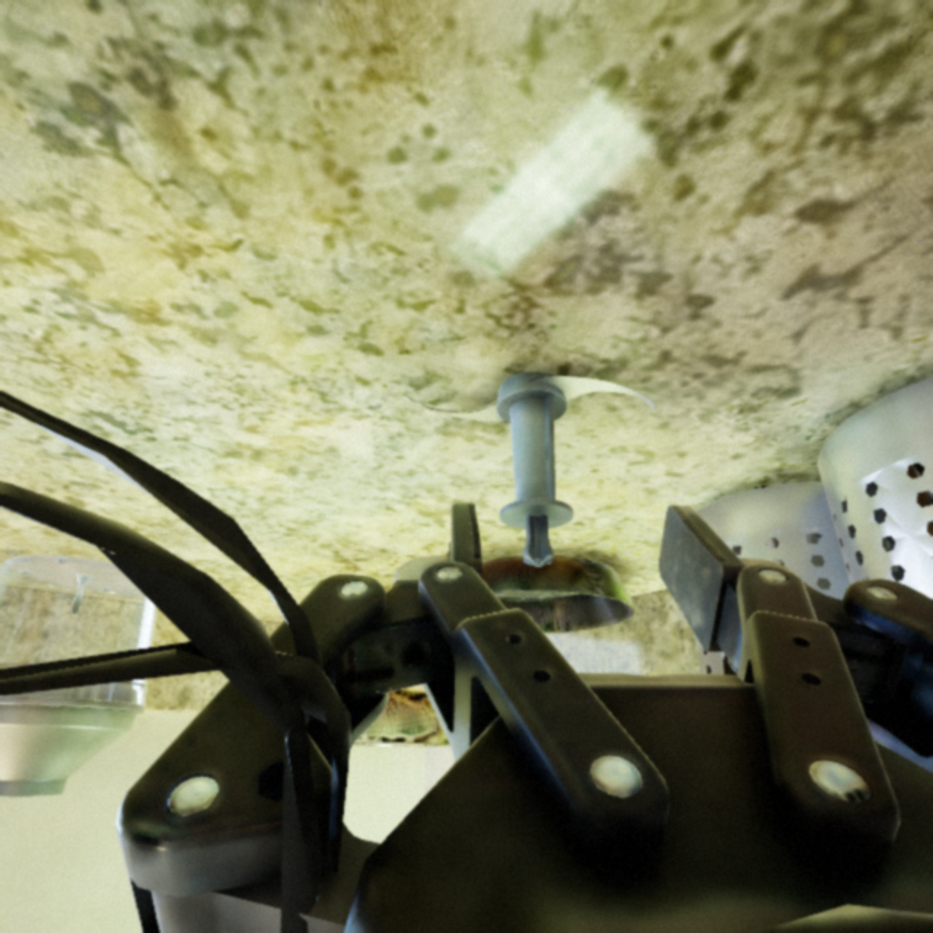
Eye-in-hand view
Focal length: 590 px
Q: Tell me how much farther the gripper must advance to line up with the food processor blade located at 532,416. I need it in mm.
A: About 70 mm along the axis.
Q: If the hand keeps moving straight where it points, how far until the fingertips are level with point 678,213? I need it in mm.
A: 26 mm or so.
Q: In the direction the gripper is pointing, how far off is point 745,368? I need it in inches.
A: Point 745,368 is 3.0 in ahead.
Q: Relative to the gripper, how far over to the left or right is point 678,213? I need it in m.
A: Just about 0.031 m to the right.
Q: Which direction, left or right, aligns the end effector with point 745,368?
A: Should be right.
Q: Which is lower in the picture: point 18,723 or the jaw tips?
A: In the picture, point 18,723 appears lower than the jaw tips.
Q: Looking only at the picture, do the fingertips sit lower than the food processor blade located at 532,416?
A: Yes.
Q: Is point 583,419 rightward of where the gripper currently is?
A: Yes.
